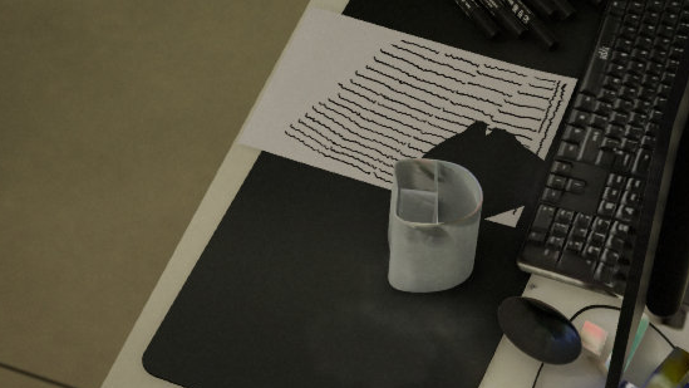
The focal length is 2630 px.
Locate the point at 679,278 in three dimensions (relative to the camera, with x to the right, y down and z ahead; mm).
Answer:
(302, 76, 2367)

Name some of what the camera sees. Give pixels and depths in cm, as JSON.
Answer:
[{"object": "black mouse", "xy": [544, 323], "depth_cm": 249.4}, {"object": "white paper", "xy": [365, 98], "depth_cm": 271.7}, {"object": "black marker", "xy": [481, 21], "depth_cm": 277.9}, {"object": "grey pen holder", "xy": [423, 249], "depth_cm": 250.0}]

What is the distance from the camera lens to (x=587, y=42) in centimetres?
278.5

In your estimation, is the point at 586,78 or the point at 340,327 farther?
the point at 586,78

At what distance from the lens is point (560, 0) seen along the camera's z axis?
2.803m

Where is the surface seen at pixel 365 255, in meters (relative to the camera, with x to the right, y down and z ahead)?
(0.021, 0.060, 2.581)

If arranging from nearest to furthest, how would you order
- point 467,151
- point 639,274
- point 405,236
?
point 639,274
point 405,236
point 467,151

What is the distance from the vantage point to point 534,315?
2.500 m

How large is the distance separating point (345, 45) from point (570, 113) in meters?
0.250

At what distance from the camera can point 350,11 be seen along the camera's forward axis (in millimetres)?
2798

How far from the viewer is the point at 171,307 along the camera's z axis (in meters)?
2.528

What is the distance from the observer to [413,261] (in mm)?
2515

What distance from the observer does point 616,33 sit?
2.779 metres

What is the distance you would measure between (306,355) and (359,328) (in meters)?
0.061

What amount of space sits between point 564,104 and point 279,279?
377 mm

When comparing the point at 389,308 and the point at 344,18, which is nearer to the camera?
the point at 389,308

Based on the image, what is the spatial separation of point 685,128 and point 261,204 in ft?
1.713

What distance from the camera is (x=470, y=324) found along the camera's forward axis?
8.302ft
